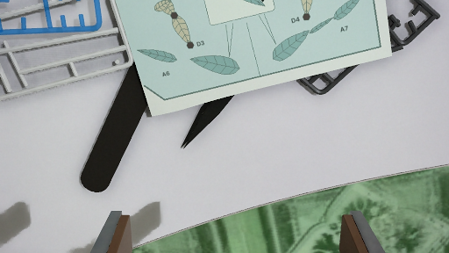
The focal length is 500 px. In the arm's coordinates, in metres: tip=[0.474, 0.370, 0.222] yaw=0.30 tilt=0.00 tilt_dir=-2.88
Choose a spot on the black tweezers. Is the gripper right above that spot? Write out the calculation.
Black tweezers: at (209, 112)
Going straight down, the gripper lands at: (232, 105)
Error right in the picture ≈ -0.015 m
Error up in the picture ≈ -0.004 m
Picture right, in the arm's axes = (cos(yaw), sin(yaw)) = (cos(0.30), sin(0.30)) = (0.955, 0.296)
Picture up, in the arm's axes = (-sin(yaw), cos(yaw)) = (-0.296, 0.955)
Move = error right · picture right + error up · picture up = -0.015 · (0.955, 0.296) + (-0.004) · (-0.296, 0.955) = (-0.013, -0.008) m
Goal = tip + move = (0.474, 0.370) + (-0.013, -0.008) = (0.461, 0.362) m
Distance to move = √((-0.013)² + (-0.008)²) = 0.015 m
Lined up (within 0.02 m)? 0.015 < 0.02, so yes
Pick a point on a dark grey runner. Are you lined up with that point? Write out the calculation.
Dark grey runner: at (428, 9)
Going straight down, the gripper lands at: (232, 105)
Error right in the picture ≈ 0.110 m
Error up in the picture ≈ 0.059 m
Picture right, in the arm's axes = (cos(yaw), sin(yaw)) = (cos(0.30), sin(0.30)) = (0.955, 0.296)
Picture up, in the arm's axes = (-sin(yaw), cos(yaw)) = (-0.296, 0.955)
Move = error right · picture right + error up · picture up = 0.110 · (0.955, 0.296) + 0.059 · (-0.296, 0.955) = (0.088, 0.089) m
Goal = tip + move = (0.474, 0.370) + (0.088, 0.089) = (0.562, 0.459) m
Distance to move = √(0.088² + 0.089²) = 0.125 m
Lined up (within 0.02 m)? 0.125 ≥ 0.02, so no
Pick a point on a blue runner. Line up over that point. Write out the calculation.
Blue runner: at (46, 29)
Going straight down, the gripper lands at: (232, 105)
Error right in the picture ≈ -0.105 m
Error up in the picture ≈ 0.048 m
Picture right, in the arm's axes = (cos(yaw), sin(yaw)) = (cos(0.30), sin(0.30)) = (0.955, 0.296)
Picture up, in the arm's axes = (-sin(yaw), cos(yaw)) = (-0.296, 0.955)
Move = error right · picture right + error up · picture up = -0.105 · (0.955, 0.296) + 0.048 · (-0.296, 0.955) = (-0.114, 0.015) m
Goal = tip + move = (0.474, 0.370) + (-0.114, 0.015) = (0.360, 0.385) m
Distance to move = √((-0.114)² + 0.015²) = 0.115 m
Already lined up (within 0.02 m)? 0.115 ≥ 0.02, so no
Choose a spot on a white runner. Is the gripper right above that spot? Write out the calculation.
White runner: at (60, 83)
Going straight down, the gripper lands at: (232, 105)
Error right in the picture ≈ -0.103 m
Error up in the picture ≈ 0.016 m
Picture right, in the arm's axes = (cos(yaw), sin(yaw)) = (cos(0.30), sin(0.30)) = (0.955, 0.296)
Picture up, in the arm's axes = (-sin(yaw), cos(yaw)) = (-0.296, 0.955)
Move = error right · picture right + error up · picture up = -0.103 · (0.955, 0.296) + 0.016 · (-0.296, 0.955) = (-0.103, -0.015) m
Goal = tip + move = (0.474, 0.370) + (-0.103, -0.015) = (0.371, 0.355) m
Distance to move = √((-0.103)² + (-0.015)²) = 0.104 m
Lined up (within 0.02 m)? 0.104 ≥ 0.02, so no
